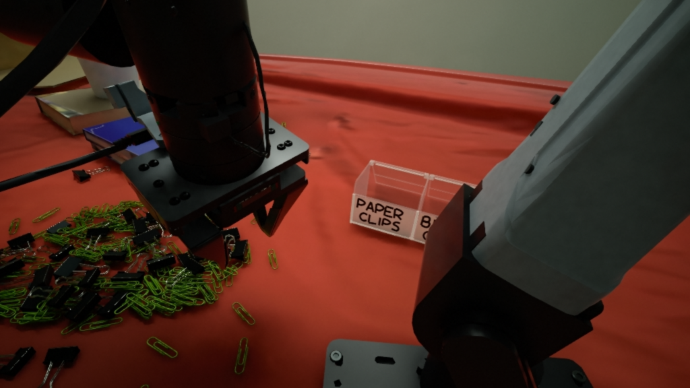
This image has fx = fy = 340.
At what distance from the camera does the black binder clip at (15, 369) appear? Tell me briefly.
Its depth is about 24.6 centimetres.
At what distance from the camera does the surface at (181, 100) appear? Tell me briefly.
Its depth is about 15.9 centimetres.
At what distance from the camera does the surface at (324, 174) appear? Tell me briefly.
Its depth is about 53.7 centimetres.
At what distance from the camera does the surface at (350, 42) appear? Tell me briefly.
Its depth is about 176.8 centimetres.
